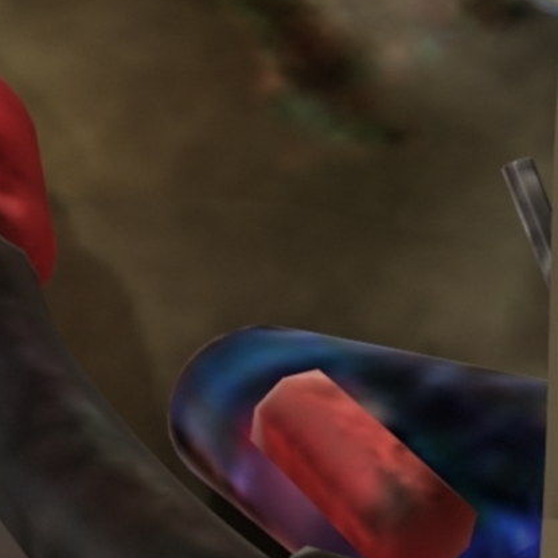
The spot at (292, 402) has a depth from the camera of 48.2 centimetres.
The estimated depth of the spot at (406, 429) from the camera is 49.9 centimetres.
A string stretched from the spot at (98, 550) to the spot at (406, 429) would measure 5.2 centimetres.
Taking depth into account, the spot at (449, 522) and the spot at (547, 238) are 3.3 centimetres apart.
The spot at (98, 550) sits 45.9 centimetres from the camera.
